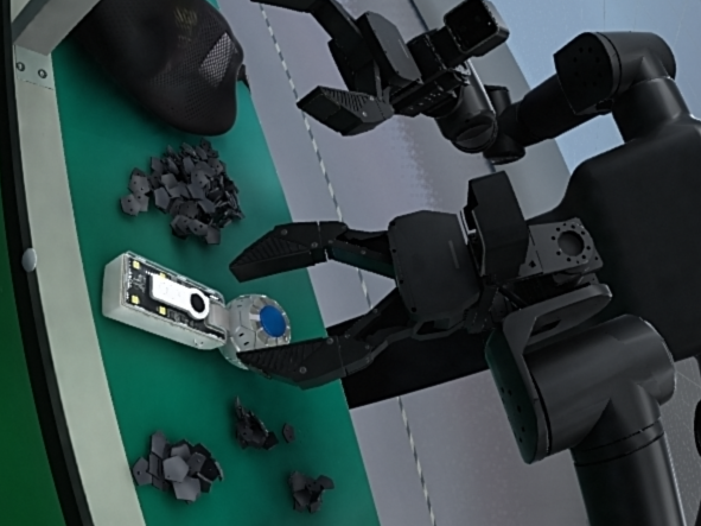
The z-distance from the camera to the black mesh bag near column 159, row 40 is 41 centimeters.
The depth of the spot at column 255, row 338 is 42 centimeters.
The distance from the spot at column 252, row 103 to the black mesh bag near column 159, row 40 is 30 centimeters.
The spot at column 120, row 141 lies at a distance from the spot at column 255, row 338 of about 21 centimeters.
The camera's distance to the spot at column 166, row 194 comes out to 43 centimeters.
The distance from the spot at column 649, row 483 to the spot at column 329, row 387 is 37 centimeters.
